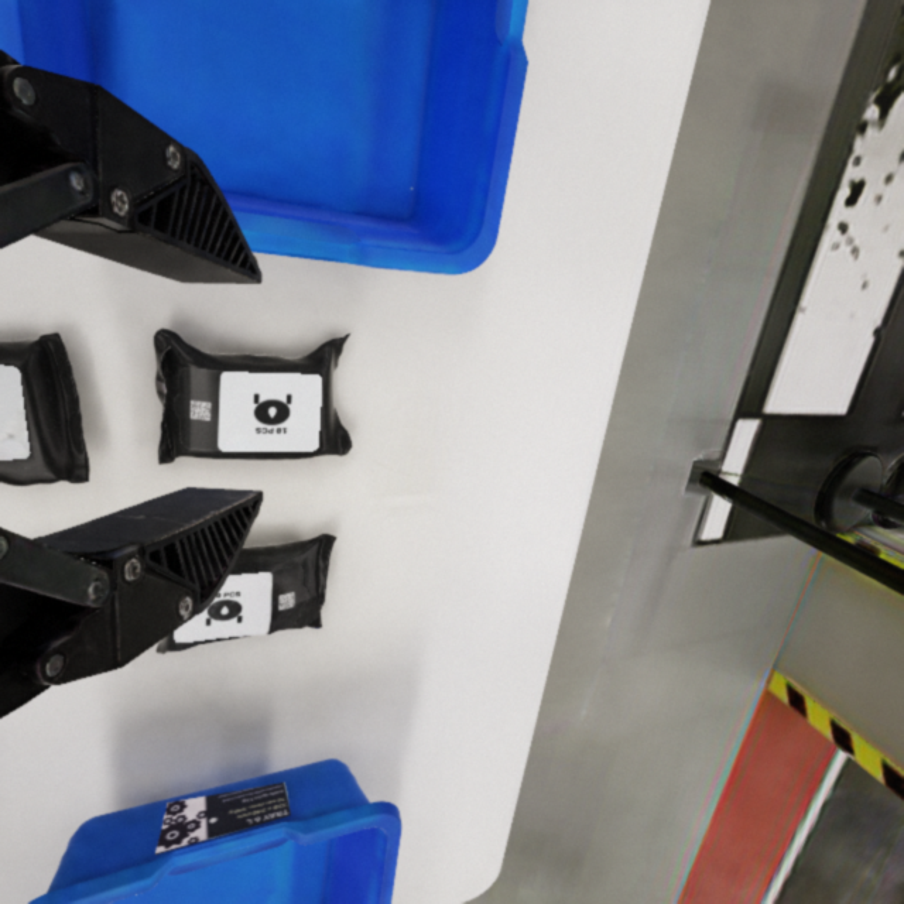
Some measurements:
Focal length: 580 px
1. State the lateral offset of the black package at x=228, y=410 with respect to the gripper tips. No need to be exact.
9 centimeters to the left
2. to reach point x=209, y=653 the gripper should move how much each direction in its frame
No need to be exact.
15 centimeters to the left, 21 centimeters down, 23 centimeters forward
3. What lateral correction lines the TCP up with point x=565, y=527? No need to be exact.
14 centimeters to the right
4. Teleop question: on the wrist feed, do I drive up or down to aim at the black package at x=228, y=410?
down
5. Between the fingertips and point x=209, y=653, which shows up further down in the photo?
point x=209, y=653
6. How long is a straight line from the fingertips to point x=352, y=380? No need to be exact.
~23 centimeters
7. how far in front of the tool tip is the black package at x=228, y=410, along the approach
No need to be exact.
~16 centimeters
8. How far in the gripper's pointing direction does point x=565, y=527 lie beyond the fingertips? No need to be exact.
~37 centimeters
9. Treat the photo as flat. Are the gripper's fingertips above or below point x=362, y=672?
above
